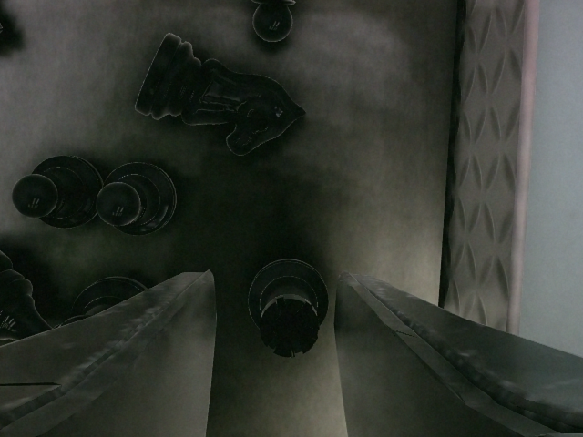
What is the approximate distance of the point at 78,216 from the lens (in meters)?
0.138

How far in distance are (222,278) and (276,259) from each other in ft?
0.042

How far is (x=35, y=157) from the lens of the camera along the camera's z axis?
142mm

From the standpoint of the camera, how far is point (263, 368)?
14.7 cm

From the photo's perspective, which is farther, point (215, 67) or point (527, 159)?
point (215, 67)

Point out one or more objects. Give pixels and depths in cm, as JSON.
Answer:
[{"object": "black pawn", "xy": [128, 191], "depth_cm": 12.1}]

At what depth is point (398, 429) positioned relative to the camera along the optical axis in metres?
0.061

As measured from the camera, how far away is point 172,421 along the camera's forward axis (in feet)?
0.221

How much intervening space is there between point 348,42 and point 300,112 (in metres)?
0.020

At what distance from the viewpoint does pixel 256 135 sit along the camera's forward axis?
5.27 inches

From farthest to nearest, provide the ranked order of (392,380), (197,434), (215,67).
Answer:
(215,67), (197,434), (392,380)

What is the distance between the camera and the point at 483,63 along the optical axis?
0.405 ft

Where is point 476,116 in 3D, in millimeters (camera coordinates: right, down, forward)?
(36, -20, 126)

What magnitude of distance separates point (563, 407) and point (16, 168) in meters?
0.133

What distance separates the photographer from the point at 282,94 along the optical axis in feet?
0.442

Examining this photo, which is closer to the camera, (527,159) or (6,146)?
(527,159)

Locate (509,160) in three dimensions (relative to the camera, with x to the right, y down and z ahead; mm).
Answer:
(36, -10, 108)
